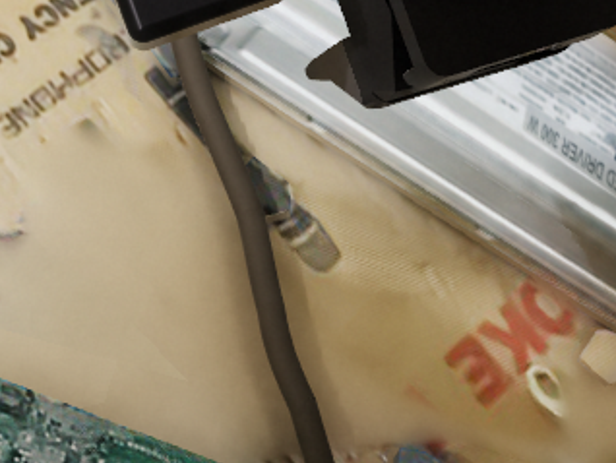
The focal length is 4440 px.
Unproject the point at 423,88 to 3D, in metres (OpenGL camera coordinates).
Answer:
(0.030, 0.037, -1.146)

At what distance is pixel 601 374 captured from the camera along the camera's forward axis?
58.57 inches

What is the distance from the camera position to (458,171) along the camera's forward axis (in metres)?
1.479

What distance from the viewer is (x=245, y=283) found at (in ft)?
4.721

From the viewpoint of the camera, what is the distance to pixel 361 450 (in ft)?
4.683

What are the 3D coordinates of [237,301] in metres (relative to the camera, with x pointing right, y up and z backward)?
(-0.023, -0.023, -1.434)

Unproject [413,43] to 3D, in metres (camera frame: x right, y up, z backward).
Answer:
(0.027, 0.048, -1.136)

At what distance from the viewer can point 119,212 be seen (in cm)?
142.9

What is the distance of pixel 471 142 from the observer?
1.468 m

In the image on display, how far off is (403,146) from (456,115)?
0.021 m

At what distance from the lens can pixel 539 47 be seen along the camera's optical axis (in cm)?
115.1

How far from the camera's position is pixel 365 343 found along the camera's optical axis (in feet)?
4.759

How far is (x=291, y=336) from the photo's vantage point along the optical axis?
1437 mm

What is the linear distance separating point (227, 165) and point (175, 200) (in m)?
0.020
